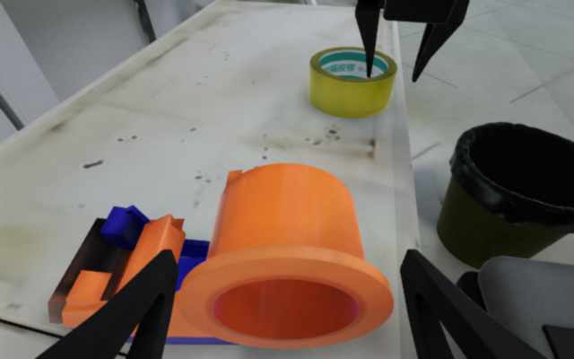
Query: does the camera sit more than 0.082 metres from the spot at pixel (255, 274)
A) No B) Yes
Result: B)
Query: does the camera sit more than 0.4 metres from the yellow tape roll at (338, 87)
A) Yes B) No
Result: B)
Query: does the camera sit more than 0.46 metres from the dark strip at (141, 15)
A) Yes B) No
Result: A)
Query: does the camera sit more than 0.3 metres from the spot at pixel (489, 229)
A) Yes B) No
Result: A)
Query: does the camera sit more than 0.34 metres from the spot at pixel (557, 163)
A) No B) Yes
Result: B)
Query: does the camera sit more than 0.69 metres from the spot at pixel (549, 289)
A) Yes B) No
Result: B)
